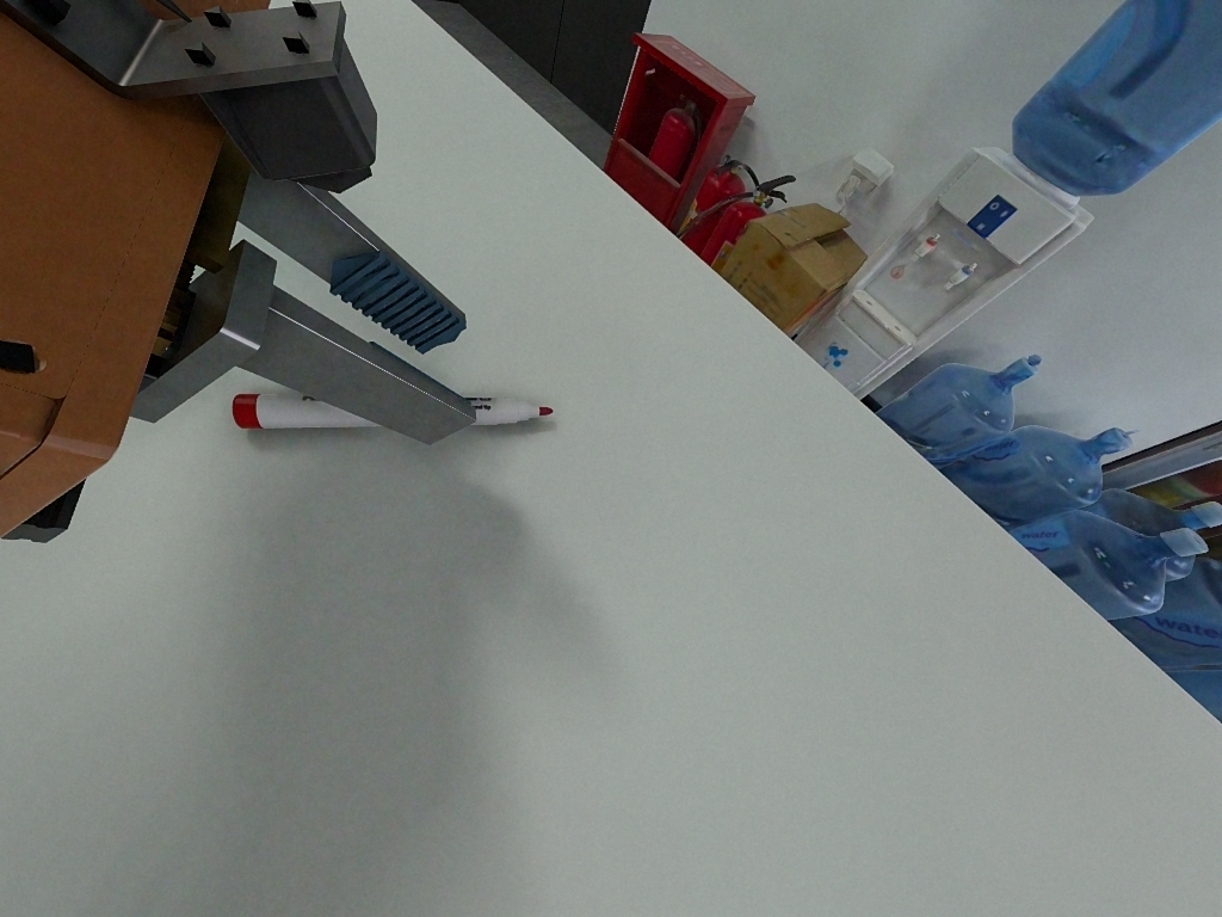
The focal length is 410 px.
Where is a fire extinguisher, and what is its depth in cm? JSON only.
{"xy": [678, 133], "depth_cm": 136.3}
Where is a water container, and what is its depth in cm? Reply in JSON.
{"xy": [1152, 61], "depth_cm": 70.0}
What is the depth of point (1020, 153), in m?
0.880
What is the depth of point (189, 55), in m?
0.071
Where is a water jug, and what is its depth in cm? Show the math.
Pixel: (957, 392)
Endpoints: (947, 364), (987, 445)
Size in pixels = √((987 - 947)² + (445 - 364)²) = 90 px
Physical size ≈ 26.5 cm
Distance = focal length × physical size / size in pixels = 410 × 26.5 / 90 = 120.7 cm
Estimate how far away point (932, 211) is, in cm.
100.4
